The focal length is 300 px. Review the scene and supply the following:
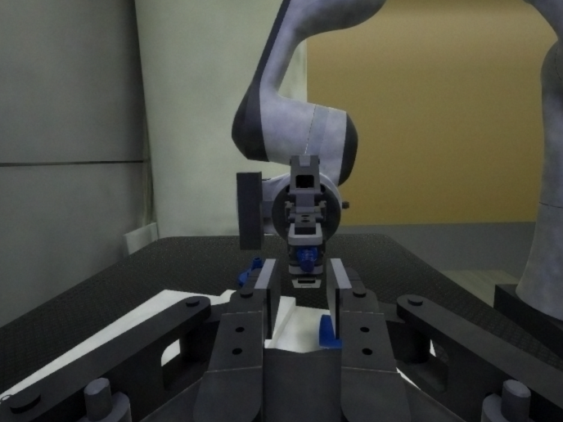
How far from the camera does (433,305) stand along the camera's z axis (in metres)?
0.10

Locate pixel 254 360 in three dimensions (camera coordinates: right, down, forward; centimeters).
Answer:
(-0.6, 3.4, 7.1)

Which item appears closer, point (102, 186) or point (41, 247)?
point (41, 247)

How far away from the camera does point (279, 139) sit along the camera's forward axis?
40.0 cm

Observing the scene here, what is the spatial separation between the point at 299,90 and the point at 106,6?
105.9cm

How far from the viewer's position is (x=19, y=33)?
1.11 m

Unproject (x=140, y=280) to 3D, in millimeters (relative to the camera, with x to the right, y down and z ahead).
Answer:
(-247, 121, 546)

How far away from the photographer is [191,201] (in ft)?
5.13

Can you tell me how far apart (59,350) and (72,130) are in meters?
1.38

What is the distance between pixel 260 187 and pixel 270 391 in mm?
288

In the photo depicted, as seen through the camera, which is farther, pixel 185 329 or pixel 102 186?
pixel 102 186

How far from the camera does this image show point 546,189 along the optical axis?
1.259 feet

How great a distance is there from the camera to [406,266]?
0.56 m

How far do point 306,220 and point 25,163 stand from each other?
144.9 centimetres

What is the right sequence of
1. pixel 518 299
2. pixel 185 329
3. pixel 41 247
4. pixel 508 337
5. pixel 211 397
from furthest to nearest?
1. pixel 41 247
2. pixel 518 299
3. pixel 508 337
4. pixel 185 329
5. pixel 211 397

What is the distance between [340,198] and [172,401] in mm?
309

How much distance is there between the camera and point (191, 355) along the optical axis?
107 mm

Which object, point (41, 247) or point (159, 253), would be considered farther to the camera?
point (41, 247)

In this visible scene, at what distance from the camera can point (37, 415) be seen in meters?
0.07

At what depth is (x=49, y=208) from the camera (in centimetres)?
135.7

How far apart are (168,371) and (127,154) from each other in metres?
1.99

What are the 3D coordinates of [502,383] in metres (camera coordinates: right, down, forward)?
(0.053, 0.041, 0.071)

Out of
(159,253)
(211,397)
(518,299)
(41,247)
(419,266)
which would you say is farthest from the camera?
(41,247)
